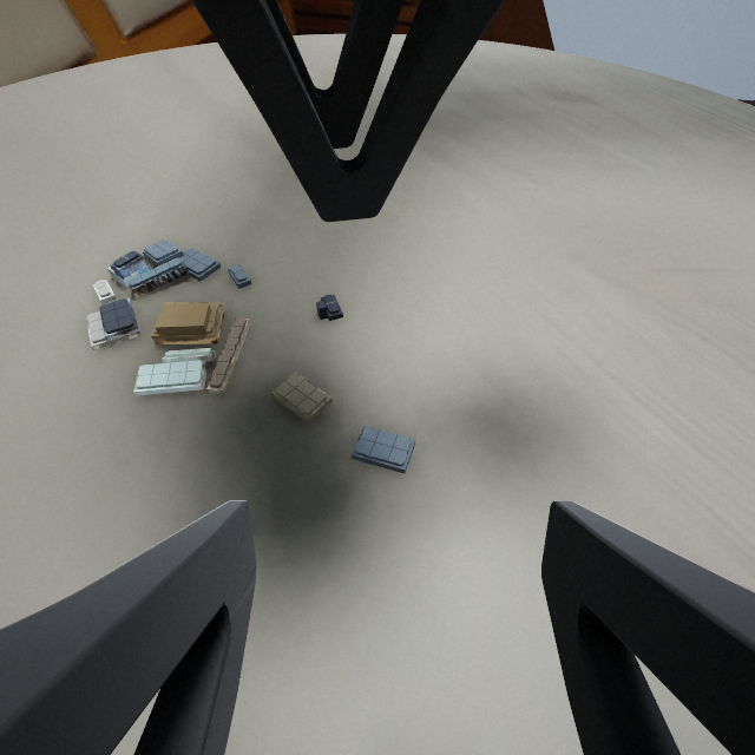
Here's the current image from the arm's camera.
[request] Camera view: the narrow pale block near column 207, row 352 left or right of the gripper?
[reply] Left.
[request] Would the tool's pointing direction hit within 4.3 cm of the long taupe bar near column 229, row 354?
[reply] No.
[request] distance camera the tan stepped block near column 197, row 315
A rough figure will do.
[reply] 27 cm.
[request] With 40 cm more along my pointing direction, would I still be short of the long taupe bar near column 229, row 354?
[reply] No.
